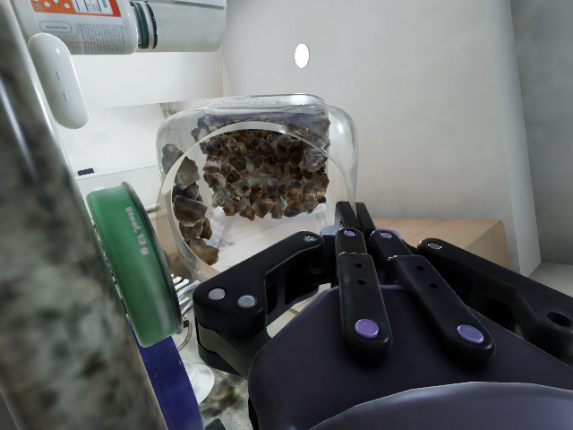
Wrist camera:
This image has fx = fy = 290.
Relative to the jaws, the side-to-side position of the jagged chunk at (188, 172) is 9 cm to the left.
